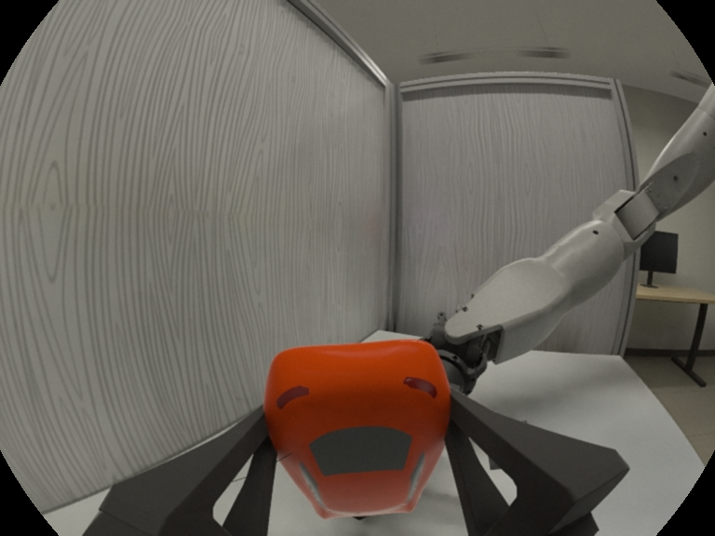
A string stretched from the orange toy car at pixel x=367, y=397 to pixel x=394, y=127 would measure 82.4 cm.
The image puts pixel x=394, y=127 at a depth of 75.5 cm.
The camera is separated from pixel x=113, y=159 by 18.1 cm.
Comparing how far pixel x=241, y=445 and pixel x=412, y=526 are from the camera, the nearer is pixel x=241, y=445.
Going straight from pixel x=113, y=159 to pixel x=548, y=413 covers 65.8 cm.
